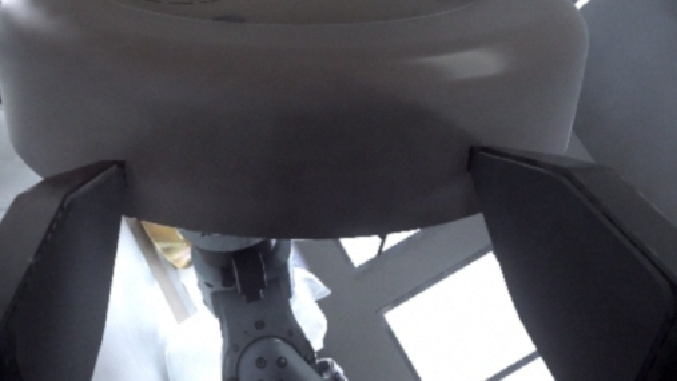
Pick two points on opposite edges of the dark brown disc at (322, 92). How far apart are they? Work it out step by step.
Physical size ≈ 13.0 cm
Opposite edges: (0, 92), (579, 92)
Apparent size = 579 − 0 = 579 px
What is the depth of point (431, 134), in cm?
10.3
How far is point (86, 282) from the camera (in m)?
0.081
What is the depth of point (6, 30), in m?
0.128
